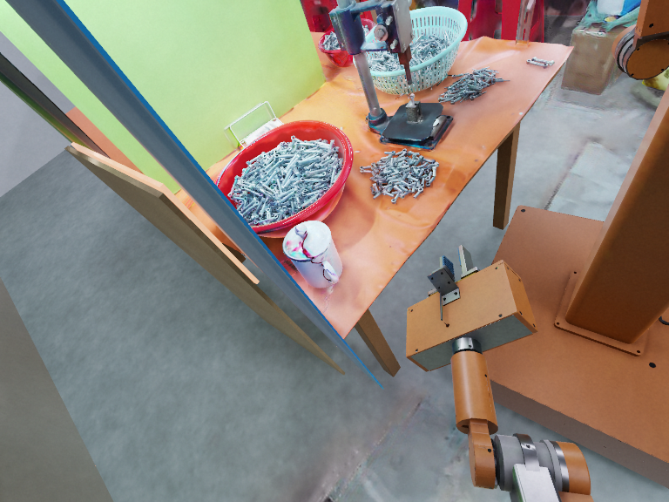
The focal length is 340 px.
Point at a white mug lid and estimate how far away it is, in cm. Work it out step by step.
Location: (310, 247)
Endpoints: (285, 255), (328, 226)
Size in the image = √((328 - 285)² + (255 - 226)²) = 52 px
Actual size ≈ 9.1 cm
Distance from the camera = focal length × actual size / size in the image = 340 × 9.1 / 52 = 59.5 cm
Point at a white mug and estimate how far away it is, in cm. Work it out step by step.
Location: (311, 271)
Endpoints: (303, 277), (339, 257)
Size in the image = √((339 - 303)² + (277 - 257)²) = 41 px
Actual size ≈ 7.8 cm
Distance from the camera = focal length × actual size / size in the image = 340 × 7.8 / 41 = 64.7 cm
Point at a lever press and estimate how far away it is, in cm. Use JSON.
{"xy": [416, 121], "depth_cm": 82.1}
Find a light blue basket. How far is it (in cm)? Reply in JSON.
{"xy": [455, 17], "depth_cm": 91.9}
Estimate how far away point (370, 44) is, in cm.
73.1
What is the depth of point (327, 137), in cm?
81.4
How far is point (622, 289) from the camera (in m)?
0.661
